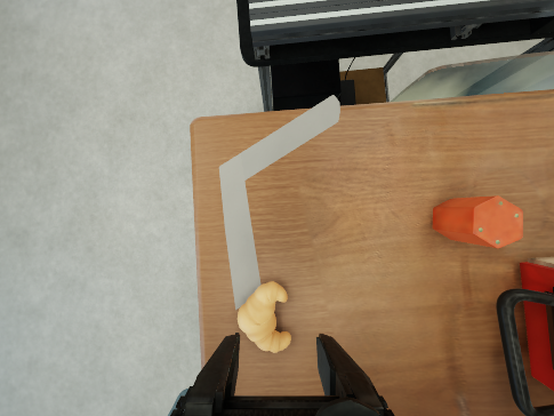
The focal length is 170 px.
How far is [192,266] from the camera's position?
2.855 ft

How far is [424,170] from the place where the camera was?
0.611 feet

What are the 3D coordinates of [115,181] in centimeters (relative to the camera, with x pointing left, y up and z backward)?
(83.3, 14.1, -87.1)

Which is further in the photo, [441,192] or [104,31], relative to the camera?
[104,31]

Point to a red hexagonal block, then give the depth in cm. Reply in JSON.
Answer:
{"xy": [506, 224], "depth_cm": 14.7}

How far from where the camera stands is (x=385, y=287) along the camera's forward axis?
0.187m

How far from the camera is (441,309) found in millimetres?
186

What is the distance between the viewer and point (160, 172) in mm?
870

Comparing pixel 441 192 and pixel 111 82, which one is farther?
pixel 111 82

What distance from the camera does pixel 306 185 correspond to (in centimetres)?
18.7

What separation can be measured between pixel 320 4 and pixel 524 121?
0.251m

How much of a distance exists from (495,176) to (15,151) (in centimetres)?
177.1

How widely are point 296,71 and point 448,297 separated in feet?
1.569

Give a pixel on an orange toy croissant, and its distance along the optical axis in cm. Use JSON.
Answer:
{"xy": [263, 320], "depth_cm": 16.6}

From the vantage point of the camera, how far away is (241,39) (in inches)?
8.94

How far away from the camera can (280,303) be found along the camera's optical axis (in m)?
0.187

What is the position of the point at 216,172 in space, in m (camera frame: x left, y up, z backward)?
(0.067, 0.040, -0.187)

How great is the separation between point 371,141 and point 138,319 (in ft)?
4.022
